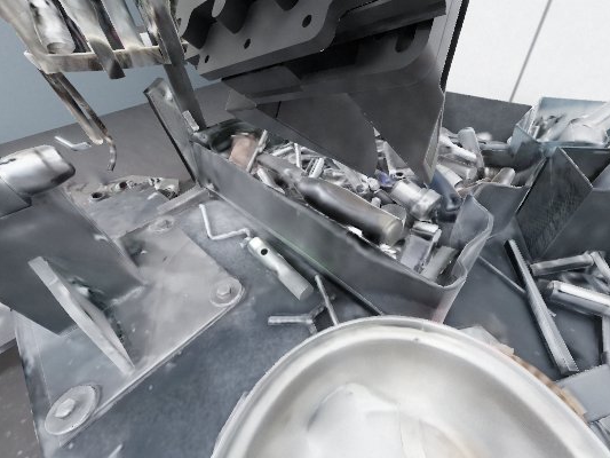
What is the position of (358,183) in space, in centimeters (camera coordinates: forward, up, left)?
(27.9, 4.8, -5.9)

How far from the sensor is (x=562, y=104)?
31.7cm

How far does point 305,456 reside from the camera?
6.55 inches

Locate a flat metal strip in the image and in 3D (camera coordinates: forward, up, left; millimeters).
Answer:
(569, 363), at (193, -108, -212)

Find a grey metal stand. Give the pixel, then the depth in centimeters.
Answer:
(70, 279), 26.3 centimeters

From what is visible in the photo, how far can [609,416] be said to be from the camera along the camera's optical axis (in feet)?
0.535

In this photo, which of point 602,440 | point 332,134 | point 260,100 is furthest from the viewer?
point 602,440

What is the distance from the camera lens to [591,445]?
101mm

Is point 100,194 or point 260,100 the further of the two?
point 100,194

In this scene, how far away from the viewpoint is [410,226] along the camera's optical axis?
0.936 ft

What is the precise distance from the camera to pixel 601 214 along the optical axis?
0.214 m

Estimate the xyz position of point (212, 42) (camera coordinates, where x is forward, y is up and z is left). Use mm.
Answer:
(78, 53, 26)

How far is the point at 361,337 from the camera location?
0.507 feet

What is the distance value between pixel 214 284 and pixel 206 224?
107mm

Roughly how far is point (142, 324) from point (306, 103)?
281 millimetres

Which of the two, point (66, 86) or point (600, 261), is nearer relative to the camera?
point (600, 261)

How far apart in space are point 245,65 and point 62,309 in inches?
12.37

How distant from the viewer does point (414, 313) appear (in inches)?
7.51

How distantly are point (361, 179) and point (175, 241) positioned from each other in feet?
0.831
